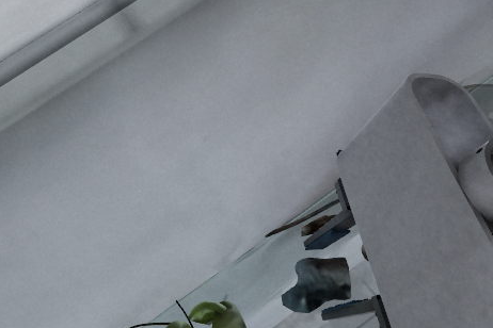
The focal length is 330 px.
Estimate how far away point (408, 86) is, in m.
0.195
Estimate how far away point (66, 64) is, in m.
0.110
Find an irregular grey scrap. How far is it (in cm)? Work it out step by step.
Pixel: (316, 274)
Edges: (294, 285), (351, 285)
Size in pixels = 351 - 294 = 57 px
Physical size ≈ 5.4 cm
Depth = focal length * physical size / size in pixels = 330 * 5.4 / 57 = 31.3 cm
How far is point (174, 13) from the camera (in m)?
0.118
